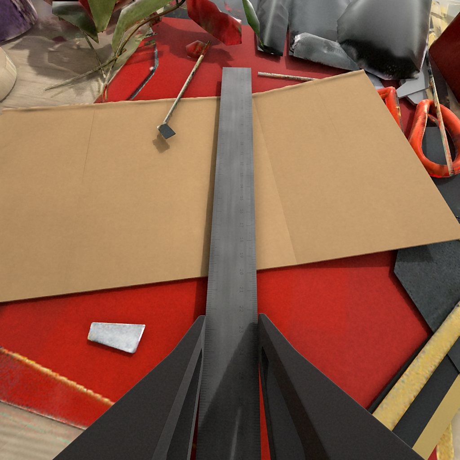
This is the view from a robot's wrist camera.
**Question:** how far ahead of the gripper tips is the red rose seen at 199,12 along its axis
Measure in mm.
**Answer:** 183 mm

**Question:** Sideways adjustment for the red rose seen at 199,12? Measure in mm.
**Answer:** Left by 31 mm

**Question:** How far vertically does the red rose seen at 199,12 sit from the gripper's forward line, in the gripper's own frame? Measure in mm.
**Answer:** Up by 209 mm

